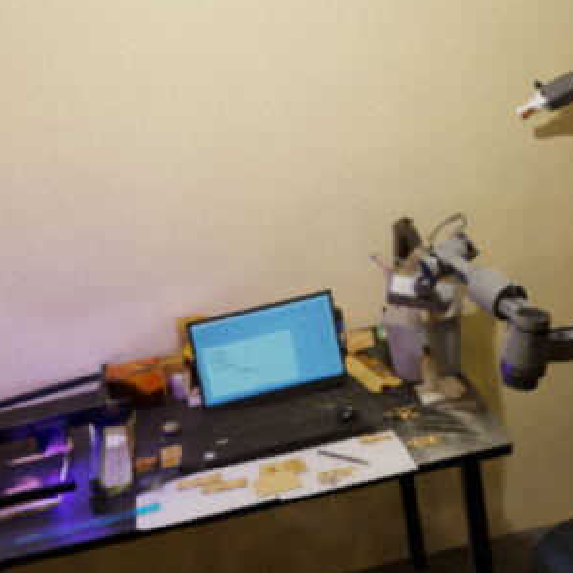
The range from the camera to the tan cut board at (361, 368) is 9.2 ft.
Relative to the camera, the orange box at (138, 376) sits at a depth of 9.1 ft.
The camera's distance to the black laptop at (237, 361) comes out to 8.7 ft.
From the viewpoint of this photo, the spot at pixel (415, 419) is 8.2 ft away.
